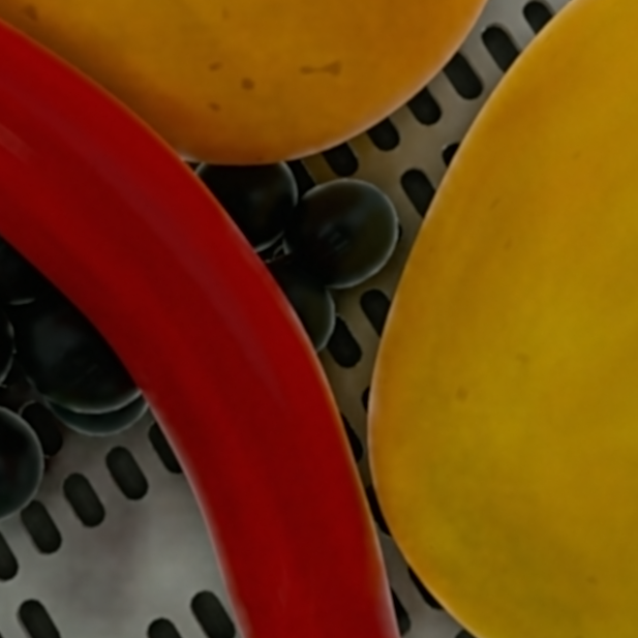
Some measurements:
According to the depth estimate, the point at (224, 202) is 4 inches from the camera.
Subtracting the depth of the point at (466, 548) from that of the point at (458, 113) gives 2 inches.
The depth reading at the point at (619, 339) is 2 inches.
